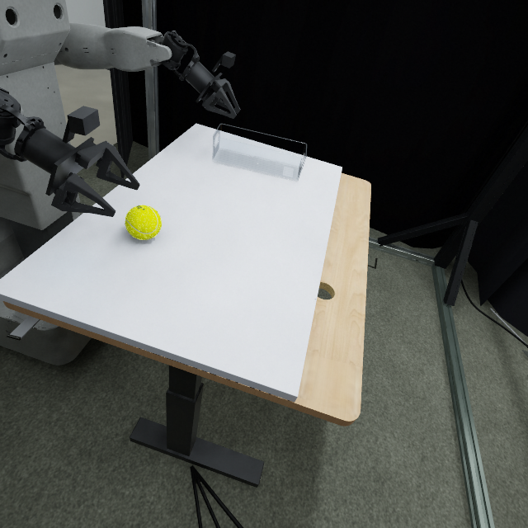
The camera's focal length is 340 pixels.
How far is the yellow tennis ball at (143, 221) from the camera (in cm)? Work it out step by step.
True size ~ 6.3 cm
Edges: (127, 230), (159, 214)
Size in the image = sqrt((159 - 127)**2 + (230 - 214)**2) = 36 px
Depth = focal length * true size / size in the image = 340 * 6.3 / 36 = 59.5 cm
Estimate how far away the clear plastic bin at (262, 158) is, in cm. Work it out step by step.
True size ~ 24.9 cm
Edges: (212, 141), (304, 163)
Size in the image = sqrt((304 - 212)**2 + (163 - 141)**2) = 95 px
Depth = focal length * true size / size in the image = 340 * 24.9 / 95 = 89.1 cm
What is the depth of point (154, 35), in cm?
86.3
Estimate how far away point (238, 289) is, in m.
0.61
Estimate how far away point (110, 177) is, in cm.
61.0
